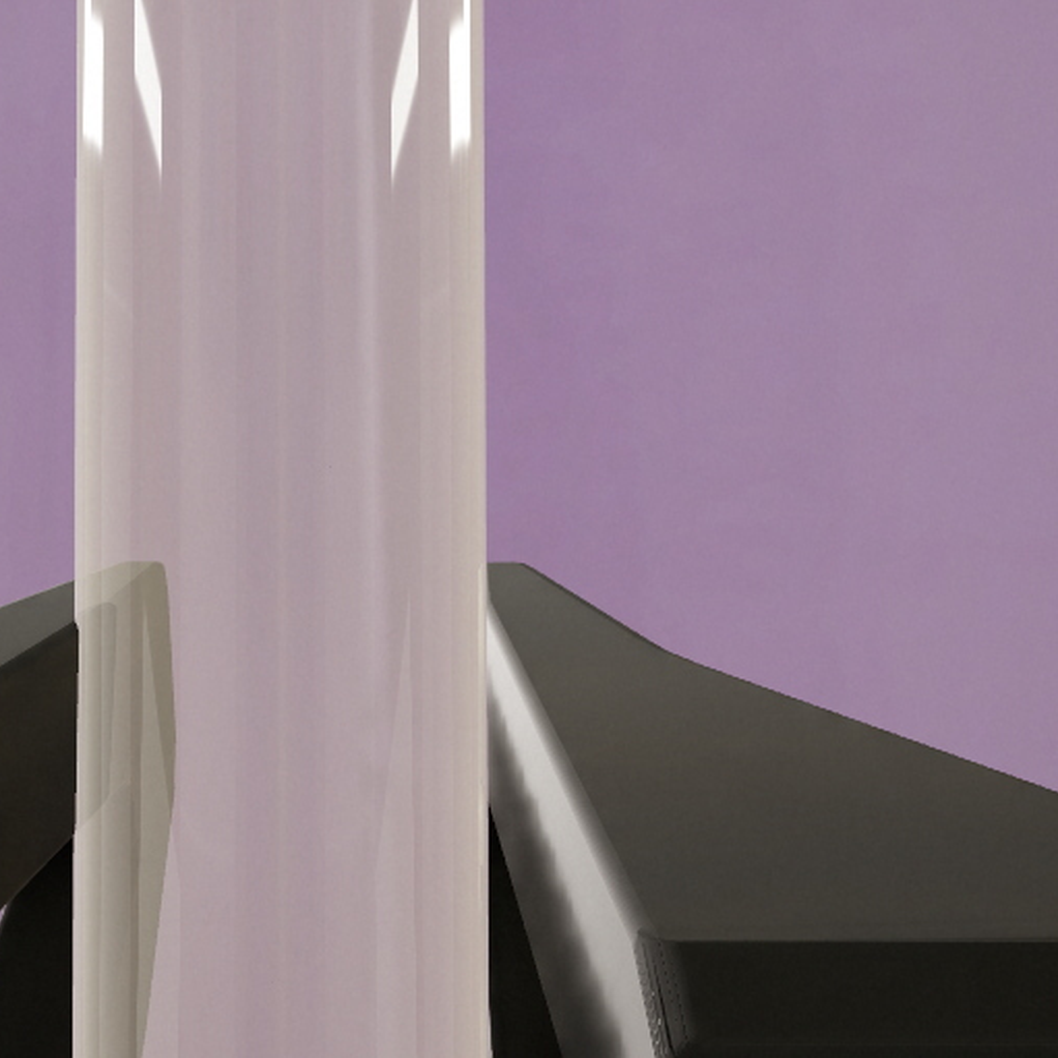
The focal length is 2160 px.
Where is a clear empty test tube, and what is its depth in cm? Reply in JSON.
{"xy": [309, 615], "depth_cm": 9.2}
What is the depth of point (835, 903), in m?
0.052
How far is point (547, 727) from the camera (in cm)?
7.4
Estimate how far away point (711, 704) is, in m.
0.078
